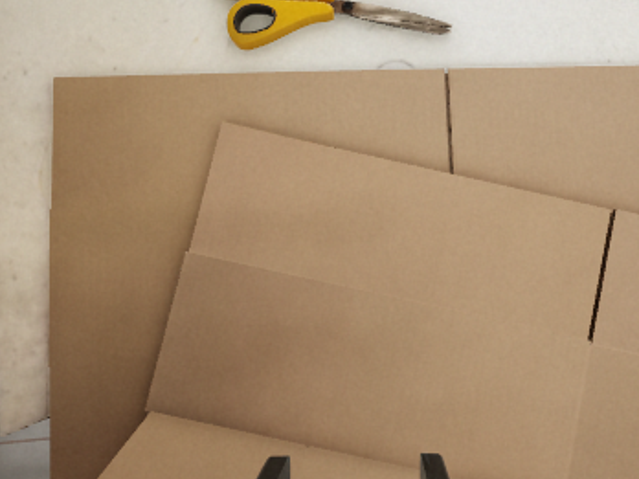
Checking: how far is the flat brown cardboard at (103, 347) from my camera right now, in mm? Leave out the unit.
354

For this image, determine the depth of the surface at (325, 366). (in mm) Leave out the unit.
321

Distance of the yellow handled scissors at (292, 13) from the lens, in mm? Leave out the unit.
339

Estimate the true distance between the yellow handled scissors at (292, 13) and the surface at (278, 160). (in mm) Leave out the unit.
130

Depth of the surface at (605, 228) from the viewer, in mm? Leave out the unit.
294

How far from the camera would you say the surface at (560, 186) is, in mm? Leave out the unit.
313

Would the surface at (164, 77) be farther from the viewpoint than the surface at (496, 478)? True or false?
True.

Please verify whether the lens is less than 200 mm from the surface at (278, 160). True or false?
False.

